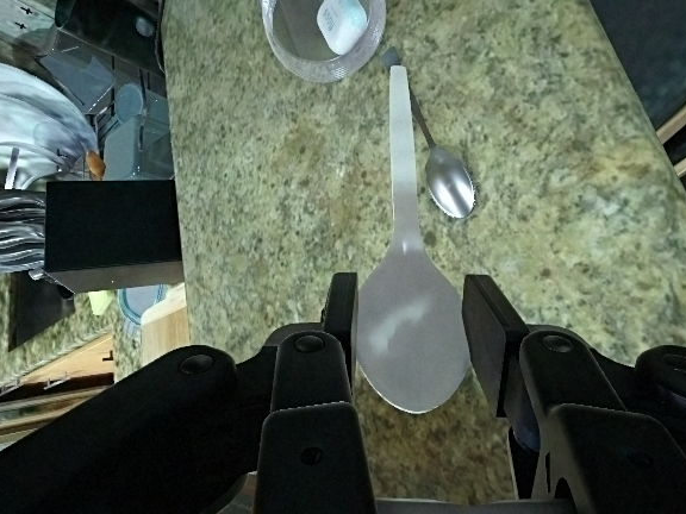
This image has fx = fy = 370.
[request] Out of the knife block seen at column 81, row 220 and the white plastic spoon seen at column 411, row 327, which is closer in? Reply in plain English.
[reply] Looking at the knife block seen at column 81, row 220 and the white plastic spoon seen at column 411, row 327, the camera sits closer to the white plastic spoon.
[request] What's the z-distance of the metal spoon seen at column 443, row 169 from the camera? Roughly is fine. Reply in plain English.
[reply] The camera sees the metal spoon seen at column 443, row 169 at a depth of 27 cm.
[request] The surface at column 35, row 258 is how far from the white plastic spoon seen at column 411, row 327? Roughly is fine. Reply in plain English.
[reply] Going straight from the white plastic spoon seen at column 411, row 327 to the surface at column 35, row 258 covers 66 cm.
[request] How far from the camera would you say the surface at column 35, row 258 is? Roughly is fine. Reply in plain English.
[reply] Relative to the camera, the surface at column 35, row 258 sits at a depth of 59 cm.
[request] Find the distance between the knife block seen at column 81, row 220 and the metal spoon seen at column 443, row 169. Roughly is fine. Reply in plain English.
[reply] The distance of the knife block seen at column 81, row 220 from the metal spoon seen at column 443, row 169 is about 49 cm.
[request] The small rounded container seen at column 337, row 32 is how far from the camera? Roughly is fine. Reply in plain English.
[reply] From the lens, the small rounded container seen at column 337, row 32 is about 34 cm away.
